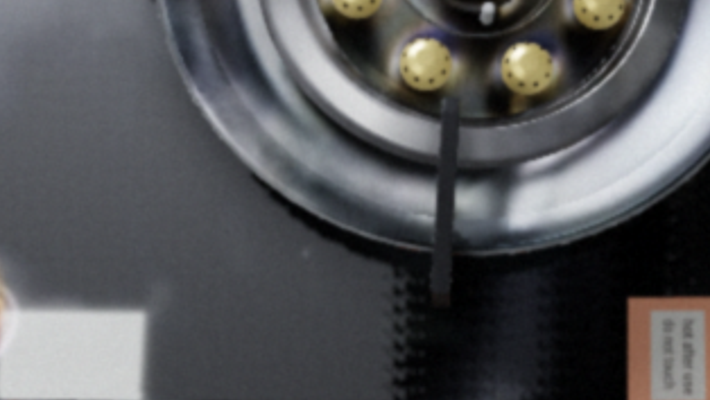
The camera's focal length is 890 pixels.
Estimate the distance between the camera and the stove burner at (426, 200).
A) 747 mm
B) 344 mm
C) 1624 mm
B)

What is the distance between the camera and the spot at pixel (258, 211)?
A) 371 mm
B) 211 mm
A)

How far is the stove burner at (426, 200) from the spot at pixel (611, 154)?
A) 161 mm
B) 75 mm
C) 110 mm
B)

Find the depth of the spot at pixel (211, 71).
A) 357 mm
B) 1655 mm
C) 993 mm
D) 595 mm
A)

How far back from the lens is the spot at pixel (281, 154)?
A) 761 mm
B) 349 mm
B)

Compute the depth of the spot at pixel (611, 154) in camera coordinates.
A) 342 mm
B) 640 mm
C) 182 mm
D) 1199 mm
A)

